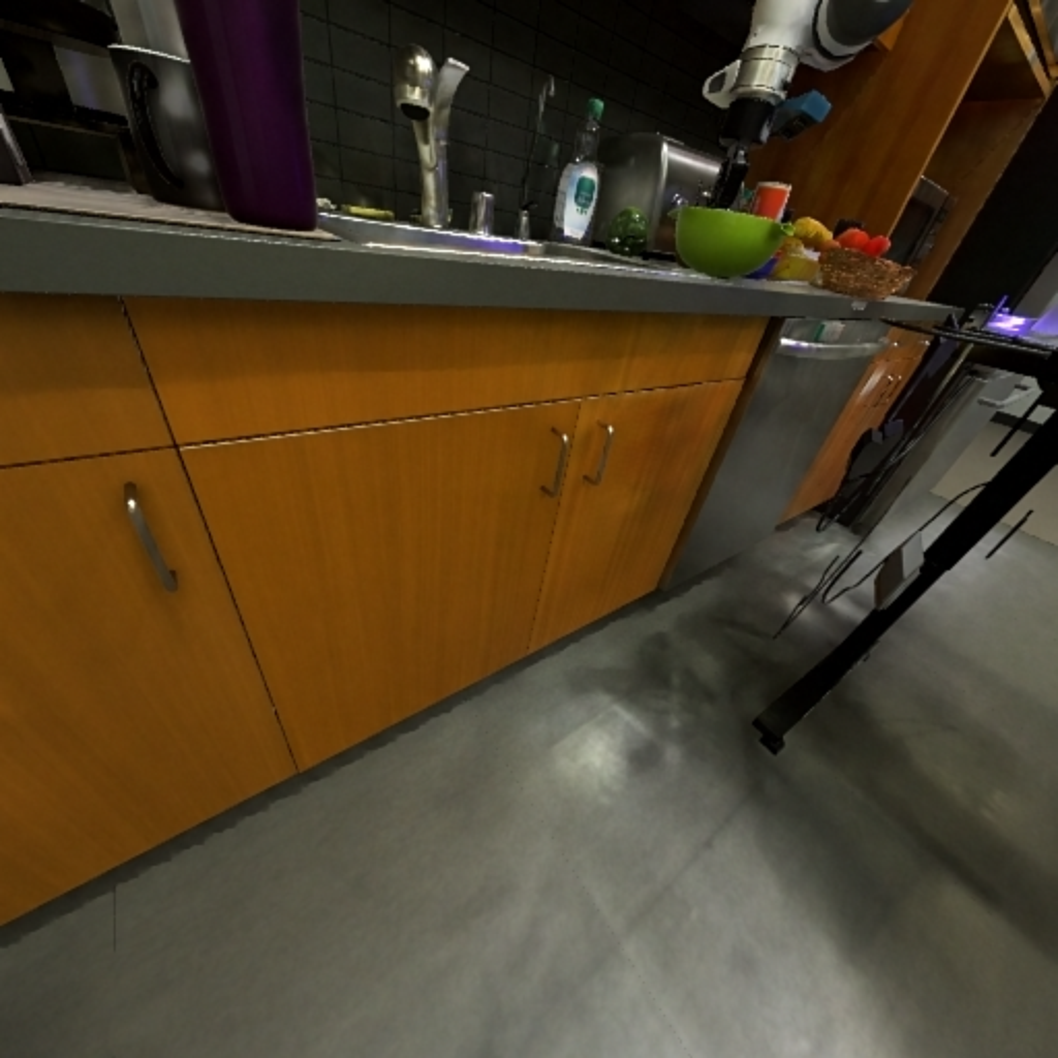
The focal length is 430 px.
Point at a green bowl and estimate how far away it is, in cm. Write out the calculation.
Position in the image: (722, 242)
Endpoints: (675, 238), (776, 251)
Size in pixels = √((776 − 675)² + (251 − 238)²) = 102 px
Real size ≈ 16.7 cm
Depth = focal length × real size ÷ size in pixels = 430 × 16.7 ÷ 102 = 70.4 cm
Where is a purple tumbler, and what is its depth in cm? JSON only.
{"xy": [259, 151], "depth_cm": 31.3}
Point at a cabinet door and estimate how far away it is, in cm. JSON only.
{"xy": [428, 592], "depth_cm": 64.6}
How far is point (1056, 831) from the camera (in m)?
0.914
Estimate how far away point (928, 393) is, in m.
1.544
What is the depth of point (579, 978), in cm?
63.5
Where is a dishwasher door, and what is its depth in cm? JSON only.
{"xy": [775, 410], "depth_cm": 96.2}
